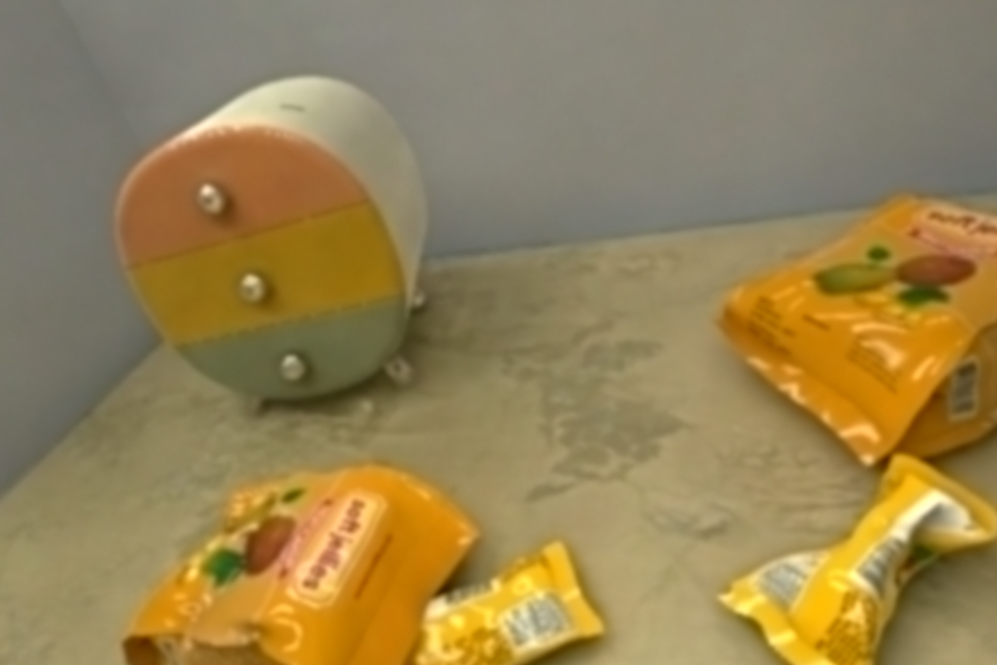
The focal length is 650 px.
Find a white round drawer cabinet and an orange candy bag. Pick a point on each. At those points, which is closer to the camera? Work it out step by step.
White round drawer cabinet: at (275, 261), depth ≈ 50.4 cm
Orange candy bag: at (946, 358), depth ≈ 32.6 cm
Depths: 32.6 < 50.4
Closer to the camera: orange candy bag
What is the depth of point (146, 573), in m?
0.486
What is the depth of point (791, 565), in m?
0.303
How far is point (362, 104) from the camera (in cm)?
56.7
